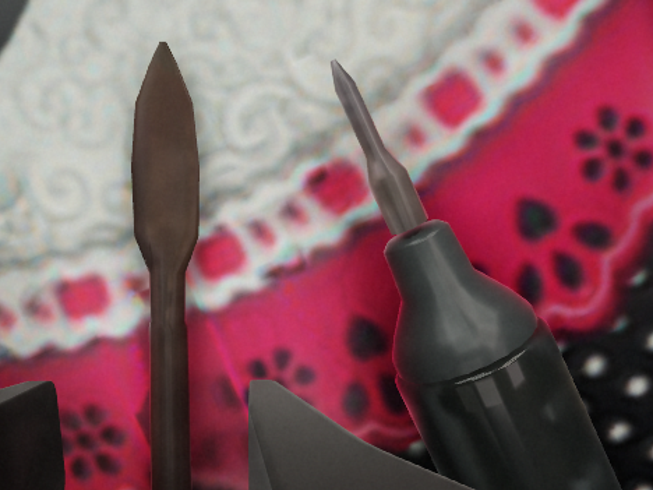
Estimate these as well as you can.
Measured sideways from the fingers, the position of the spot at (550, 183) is 46 millimetres to the right.
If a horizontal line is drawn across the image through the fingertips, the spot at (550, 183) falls above it.
